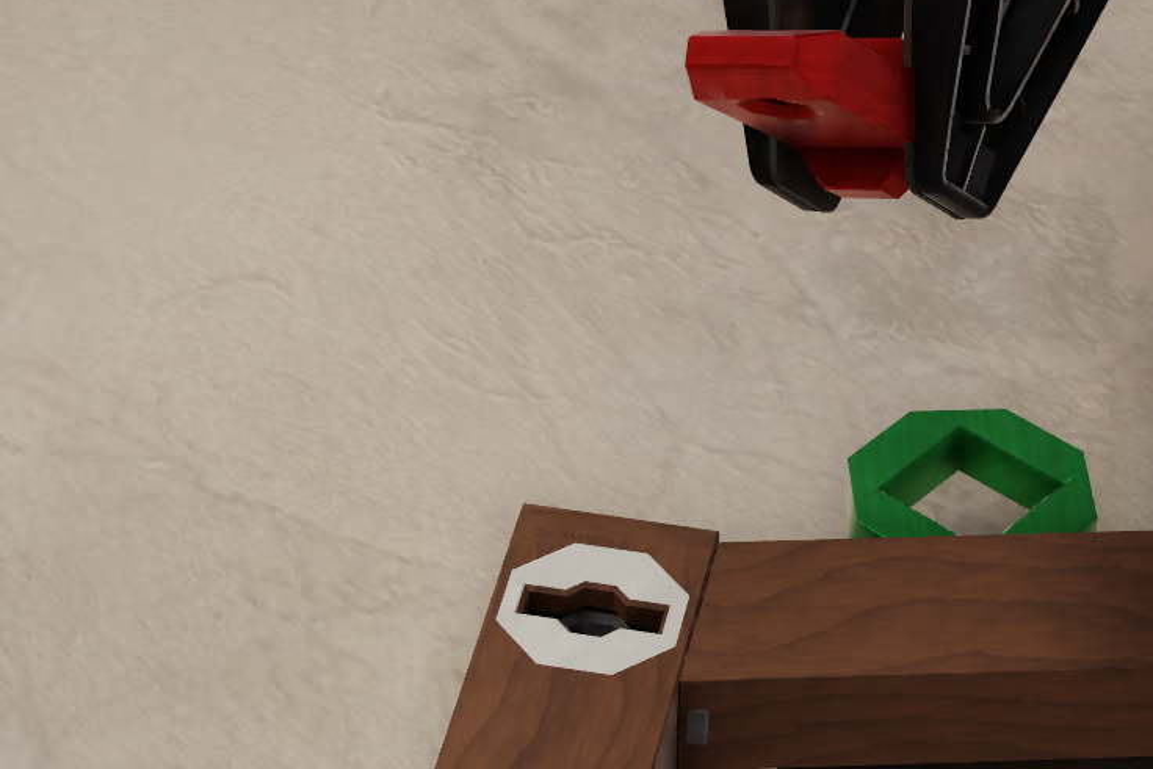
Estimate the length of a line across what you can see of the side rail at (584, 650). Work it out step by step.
Physical size ≈ 2.6 cm
Edge pixels: (479, 631), (681, 669)
Size in pixels = √((681 − 479)² + (669 − 631)²) = 206 px
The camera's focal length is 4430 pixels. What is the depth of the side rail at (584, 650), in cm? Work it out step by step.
Depth = focal length × physical size / size in pixels = 4430 × 2.6 / 206 = 55.9 cm
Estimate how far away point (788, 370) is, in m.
0.636
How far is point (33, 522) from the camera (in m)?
0.604
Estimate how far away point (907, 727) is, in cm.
55.9
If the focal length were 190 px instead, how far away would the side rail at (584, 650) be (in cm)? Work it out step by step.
Depth = focal length × physical size / size in pixels = 190 × 2.6 / 206 = 2.4 cm
